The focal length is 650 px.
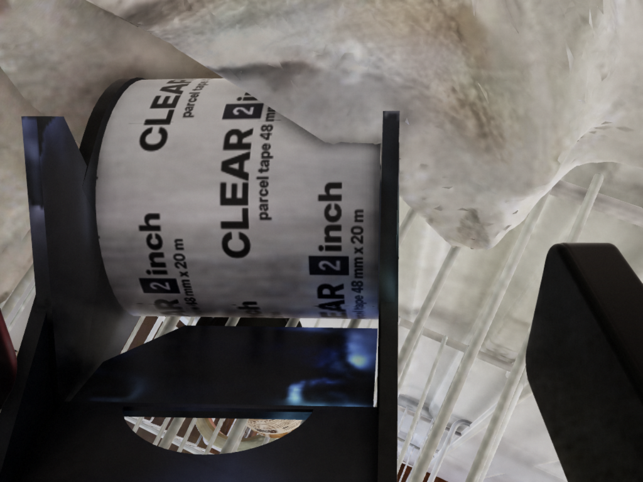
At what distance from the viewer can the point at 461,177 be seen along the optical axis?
107 mm

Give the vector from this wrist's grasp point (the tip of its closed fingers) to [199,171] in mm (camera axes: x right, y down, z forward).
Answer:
(-14, -17, 21)

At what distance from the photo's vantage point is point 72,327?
0.350 ft

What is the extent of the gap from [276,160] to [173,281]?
0.03 metres

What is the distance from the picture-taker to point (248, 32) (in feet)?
0.30

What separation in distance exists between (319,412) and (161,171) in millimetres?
49

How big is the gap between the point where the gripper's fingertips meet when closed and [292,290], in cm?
2.5

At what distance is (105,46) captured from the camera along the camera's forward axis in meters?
0.13

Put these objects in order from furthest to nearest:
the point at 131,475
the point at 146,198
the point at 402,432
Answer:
the point at 402,432, the point at 146,198, the point at 131,475

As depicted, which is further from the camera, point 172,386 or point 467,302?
point 467,302

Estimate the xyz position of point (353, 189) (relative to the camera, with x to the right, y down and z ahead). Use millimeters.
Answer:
(5, -9, 108)

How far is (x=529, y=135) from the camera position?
88 millimetres

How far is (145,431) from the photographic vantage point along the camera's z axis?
1.40 meters

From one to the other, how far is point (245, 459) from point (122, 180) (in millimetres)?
52

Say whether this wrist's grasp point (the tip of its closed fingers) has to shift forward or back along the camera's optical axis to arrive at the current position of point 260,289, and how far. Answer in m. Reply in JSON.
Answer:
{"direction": "forward", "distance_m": 0.025}

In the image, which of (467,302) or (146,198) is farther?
(467,302)

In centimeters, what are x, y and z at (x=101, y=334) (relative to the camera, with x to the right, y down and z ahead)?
(-3.9, 1.7, 11.7)

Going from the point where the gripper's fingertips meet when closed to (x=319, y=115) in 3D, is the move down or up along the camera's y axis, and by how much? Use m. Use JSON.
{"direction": "up", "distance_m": 0.026}

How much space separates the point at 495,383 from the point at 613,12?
1.142ft

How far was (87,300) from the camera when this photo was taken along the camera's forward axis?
0.11 metres

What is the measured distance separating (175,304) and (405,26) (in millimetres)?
65

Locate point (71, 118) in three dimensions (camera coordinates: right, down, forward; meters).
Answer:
(-0.054, -0.027, 0.141)

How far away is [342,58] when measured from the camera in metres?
0.10

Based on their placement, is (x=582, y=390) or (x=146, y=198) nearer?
(x=582, y=390)

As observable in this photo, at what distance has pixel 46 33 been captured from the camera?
0.11 metres

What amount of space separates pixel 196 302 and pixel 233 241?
17mm

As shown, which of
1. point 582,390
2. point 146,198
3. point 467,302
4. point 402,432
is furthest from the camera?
point 402,432
